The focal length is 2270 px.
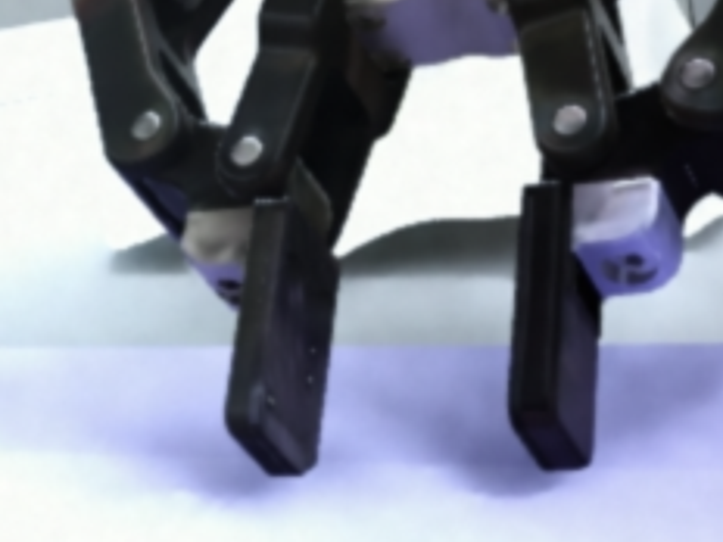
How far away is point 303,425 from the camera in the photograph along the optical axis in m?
0.338

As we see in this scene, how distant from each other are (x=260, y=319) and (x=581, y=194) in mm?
49

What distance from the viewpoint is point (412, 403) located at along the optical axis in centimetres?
36.6

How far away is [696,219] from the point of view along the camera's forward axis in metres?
0.473

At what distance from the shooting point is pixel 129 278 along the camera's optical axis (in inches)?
20.51

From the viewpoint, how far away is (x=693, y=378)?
357 mm

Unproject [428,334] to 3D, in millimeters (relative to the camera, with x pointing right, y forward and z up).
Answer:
(12, 426, -12)

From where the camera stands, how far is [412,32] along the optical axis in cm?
35.9

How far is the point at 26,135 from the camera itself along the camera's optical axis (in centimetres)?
81.2

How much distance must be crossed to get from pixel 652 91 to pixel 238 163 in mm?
62

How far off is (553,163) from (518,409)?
0.125 ft

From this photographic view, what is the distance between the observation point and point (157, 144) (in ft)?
1.149

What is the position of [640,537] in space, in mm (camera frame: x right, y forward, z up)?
(34, 287, -33)
